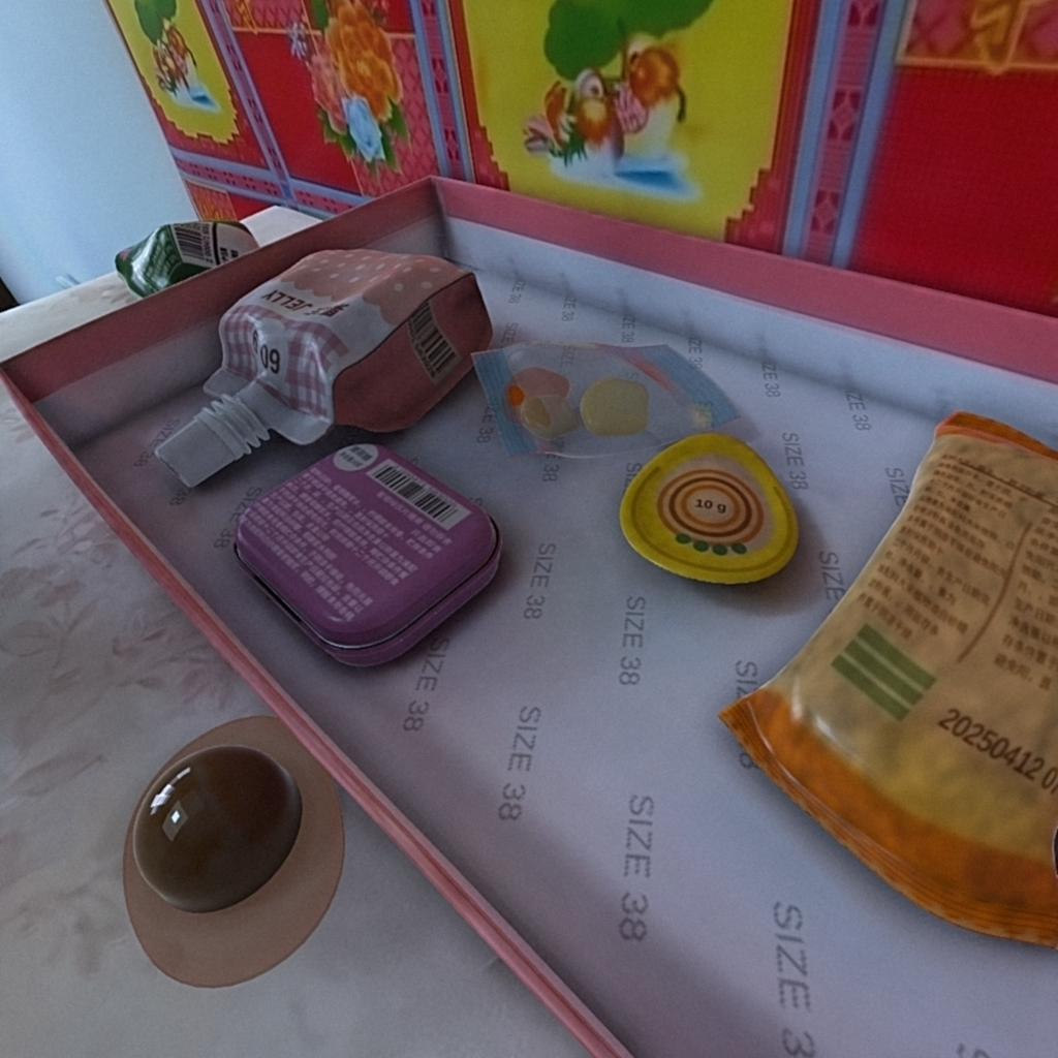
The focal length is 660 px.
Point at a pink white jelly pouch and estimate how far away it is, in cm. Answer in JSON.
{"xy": [333, 313], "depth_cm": 18.6}
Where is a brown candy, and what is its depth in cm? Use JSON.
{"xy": [223, 856], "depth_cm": 10.8}
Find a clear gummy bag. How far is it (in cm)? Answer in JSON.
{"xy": [589, 392], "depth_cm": 17.4}
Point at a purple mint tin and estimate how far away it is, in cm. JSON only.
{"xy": [353, 595], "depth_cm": 13.9}
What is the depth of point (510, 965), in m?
0.076
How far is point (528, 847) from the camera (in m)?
0.114
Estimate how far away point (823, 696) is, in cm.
10.5
